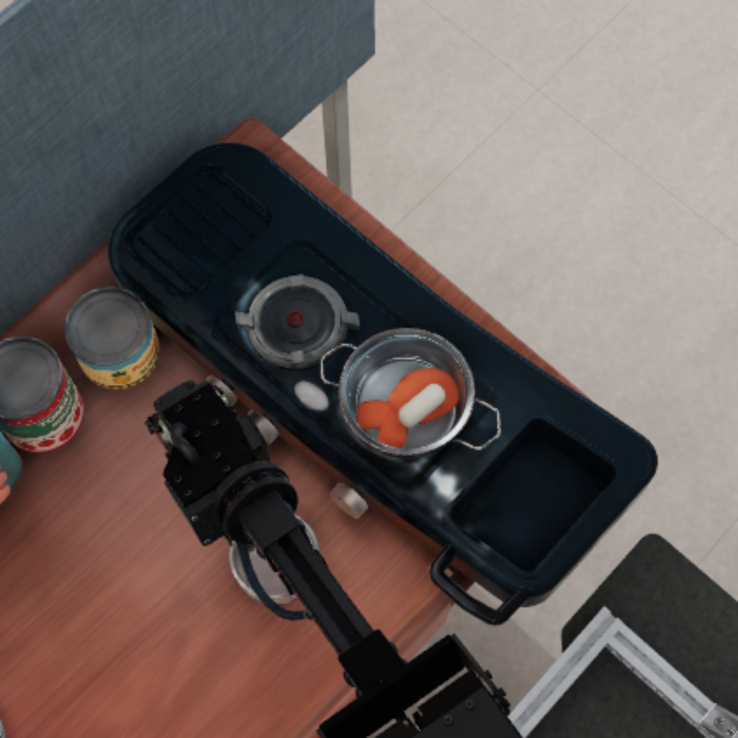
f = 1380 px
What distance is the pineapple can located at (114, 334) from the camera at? 1058 mm
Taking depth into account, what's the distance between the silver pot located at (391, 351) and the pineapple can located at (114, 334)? 212 mm
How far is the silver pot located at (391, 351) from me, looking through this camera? 1040 mm
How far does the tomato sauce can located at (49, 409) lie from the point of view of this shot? 1013 mm
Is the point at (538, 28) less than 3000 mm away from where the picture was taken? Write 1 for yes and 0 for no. 1
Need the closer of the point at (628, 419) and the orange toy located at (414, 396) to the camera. the orange toy located at (414, 396)
